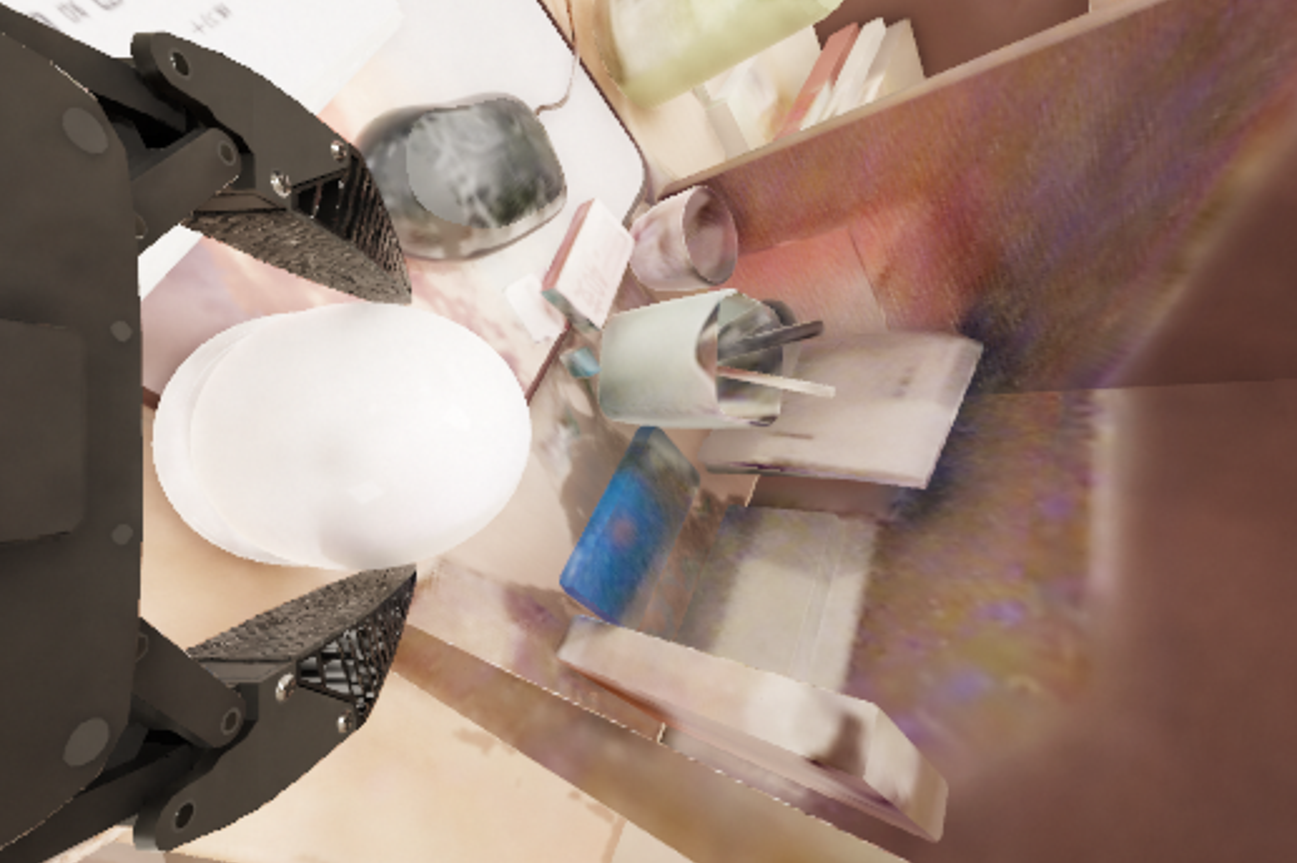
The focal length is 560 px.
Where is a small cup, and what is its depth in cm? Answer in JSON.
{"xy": [671, 249], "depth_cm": 34.5}
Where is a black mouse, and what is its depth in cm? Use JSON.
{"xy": [452, 206], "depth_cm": 24.5}
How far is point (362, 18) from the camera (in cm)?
24.2
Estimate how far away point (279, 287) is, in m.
0.224
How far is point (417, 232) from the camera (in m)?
0.242
